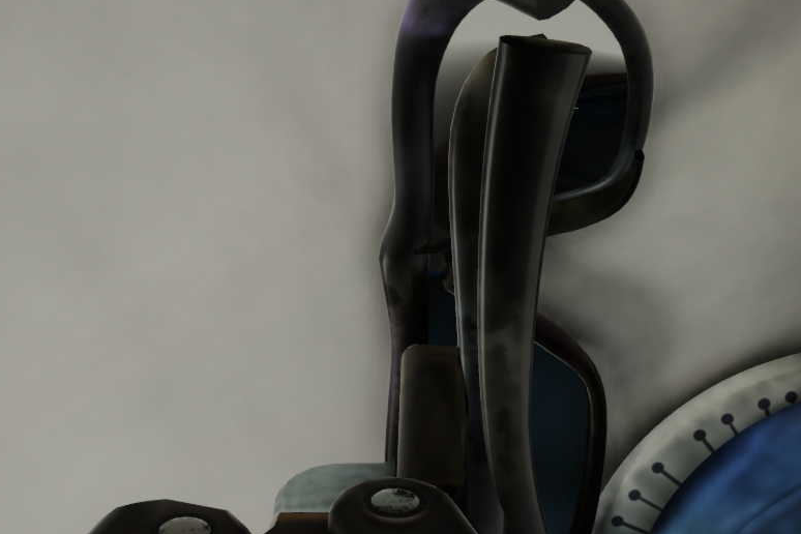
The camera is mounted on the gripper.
The spot at (x=5, y=238) is positioned to the gripper's left.
To be level with the spot at (x=5, y=238), the gripper must still advance 6.9 cm.
